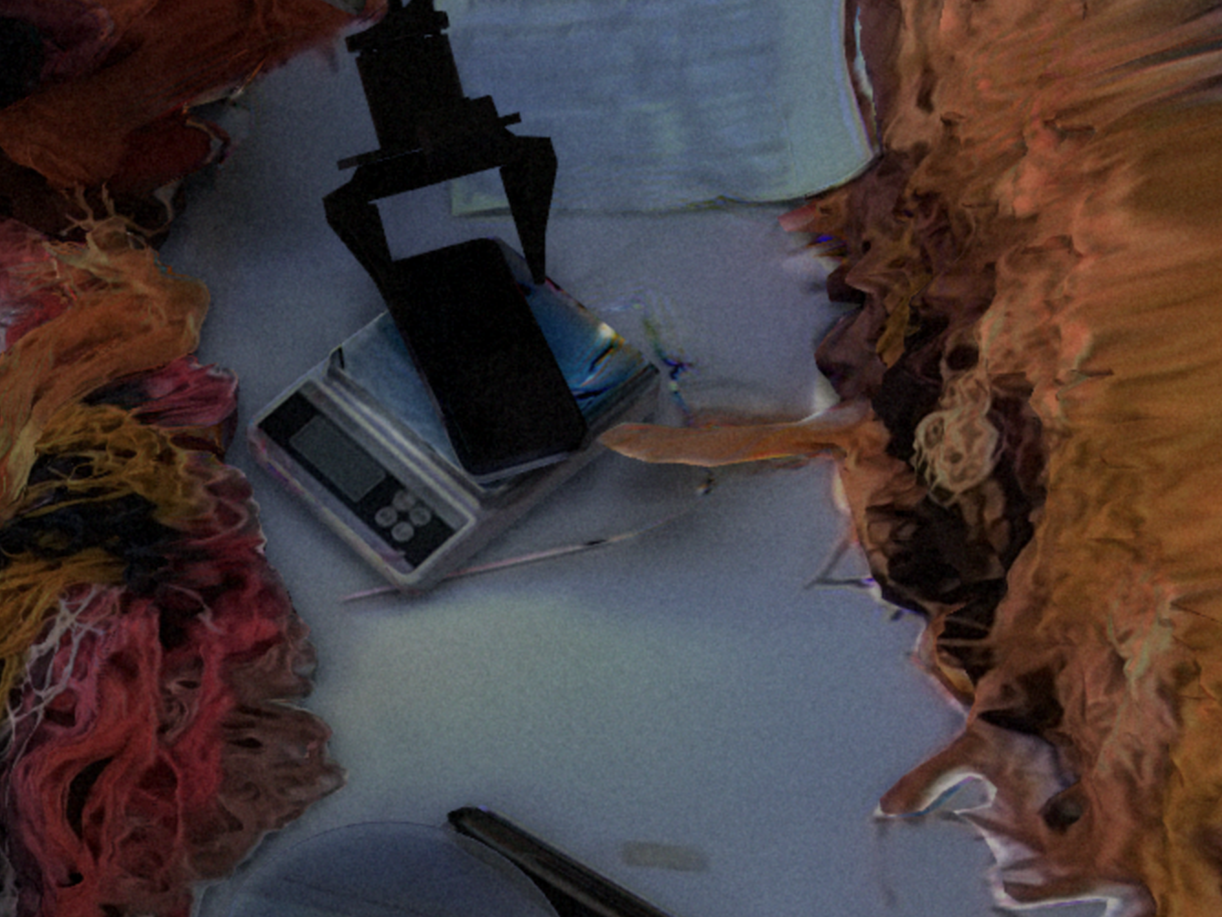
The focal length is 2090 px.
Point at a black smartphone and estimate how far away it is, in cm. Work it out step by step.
Pixel: (456, 299)
Edges: (424, 386), (541, 332)
Size in pixels = √((541 - 424)² + (386 - 332)²) = 129 px
Actual size ≈ 8.3 cm
Distance from the camera = focal length · actual size / size in pixels = 2090 · 8.3 / 129 = 134.5 cm
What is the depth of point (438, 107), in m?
1.167
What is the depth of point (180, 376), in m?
1.294
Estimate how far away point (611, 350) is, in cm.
130.4
